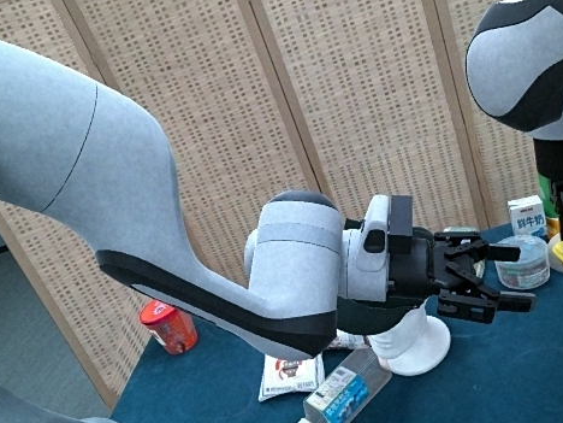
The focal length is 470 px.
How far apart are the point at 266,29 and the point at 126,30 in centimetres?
36.5

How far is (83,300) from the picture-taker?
139.1cm

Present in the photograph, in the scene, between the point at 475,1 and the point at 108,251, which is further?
the point at 475,1

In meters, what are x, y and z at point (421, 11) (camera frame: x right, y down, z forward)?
(0.360, -0.512, 1.200)

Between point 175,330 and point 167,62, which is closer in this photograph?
point 175,330

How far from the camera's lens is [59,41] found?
124.3cm

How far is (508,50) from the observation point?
322 millimetres

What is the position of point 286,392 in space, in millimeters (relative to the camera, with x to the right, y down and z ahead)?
(11, 349, 901)

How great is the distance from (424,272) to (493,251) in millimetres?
117

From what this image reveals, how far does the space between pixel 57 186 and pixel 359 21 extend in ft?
3.506

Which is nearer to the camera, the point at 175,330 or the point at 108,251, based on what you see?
the point at 108,251

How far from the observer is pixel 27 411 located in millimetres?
330

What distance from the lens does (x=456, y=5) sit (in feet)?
3.880

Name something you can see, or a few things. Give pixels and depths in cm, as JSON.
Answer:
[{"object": "red tub", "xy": [185, 335], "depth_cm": 117.1}, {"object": "clear round tub", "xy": [508, 274], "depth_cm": 92.4}, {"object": "clear bottle", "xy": [344, 387], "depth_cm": 78.9}]

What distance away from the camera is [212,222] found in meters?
1.464

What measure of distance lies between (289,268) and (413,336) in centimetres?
38.5

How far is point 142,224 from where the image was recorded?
360mm

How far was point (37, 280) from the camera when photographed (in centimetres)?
133.0
